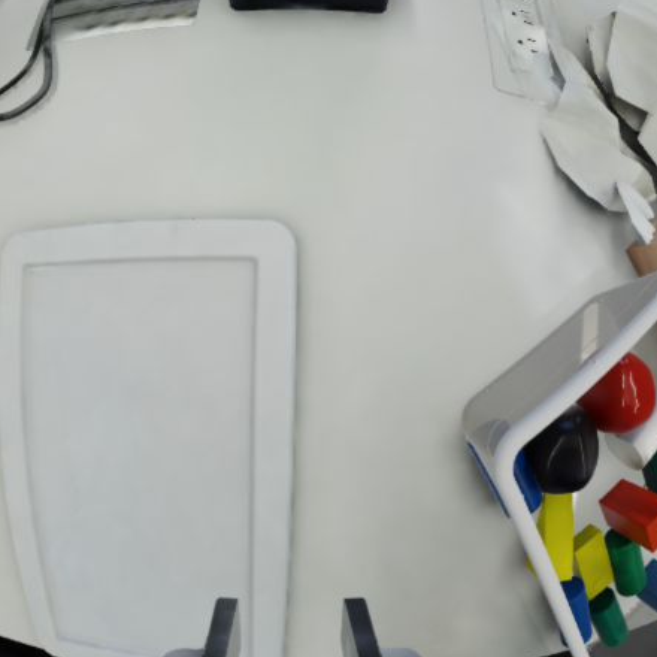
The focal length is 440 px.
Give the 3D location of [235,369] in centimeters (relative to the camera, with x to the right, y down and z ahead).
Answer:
(-5.5, 2.4, 25.0)

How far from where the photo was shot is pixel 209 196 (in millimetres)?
258

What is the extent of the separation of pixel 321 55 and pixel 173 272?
183 millimetres

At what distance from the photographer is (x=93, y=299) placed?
0.793 feet

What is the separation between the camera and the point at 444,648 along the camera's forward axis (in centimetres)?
26.7

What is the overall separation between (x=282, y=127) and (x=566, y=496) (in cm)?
32.1

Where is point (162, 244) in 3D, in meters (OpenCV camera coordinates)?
(-0.097, -0.052, 0.242)

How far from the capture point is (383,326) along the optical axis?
266 mm

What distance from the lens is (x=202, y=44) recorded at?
0.851 ft

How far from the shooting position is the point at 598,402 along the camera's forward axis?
0.799ft

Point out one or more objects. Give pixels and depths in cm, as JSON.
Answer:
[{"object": "red block", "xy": [645, 511], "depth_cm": 23.1}, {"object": "white bin lid", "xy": [123, 330], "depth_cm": 24.3}, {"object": "crumpled white paper", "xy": [572, 124], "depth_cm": 27.3}]

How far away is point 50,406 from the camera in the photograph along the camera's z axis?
237 millimetres

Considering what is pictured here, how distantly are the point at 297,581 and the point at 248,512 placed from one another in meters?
0.064

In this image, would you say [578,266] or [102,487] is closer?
[102,487]

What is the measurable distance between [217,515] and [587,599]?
0.300 meters

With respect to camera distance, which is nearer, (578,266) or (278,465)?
(278,465)

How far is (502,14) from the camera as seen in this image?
28.1 centimetres
